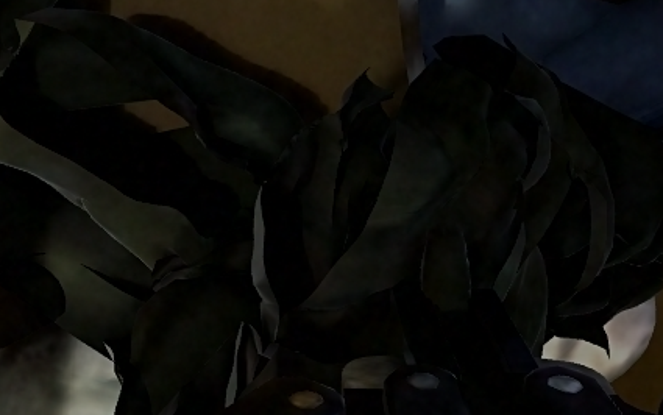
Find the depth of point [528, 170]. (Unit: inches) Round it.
around 7in
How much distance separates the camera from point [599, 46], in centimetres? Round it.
around 28cm
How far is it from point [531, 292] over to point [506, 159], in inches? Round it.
around 2in
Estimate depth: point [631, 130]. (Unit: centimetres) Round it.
around 24cm
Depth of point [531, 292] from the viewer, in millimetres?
around 215mm
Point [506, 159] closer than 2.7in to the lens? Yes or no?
no
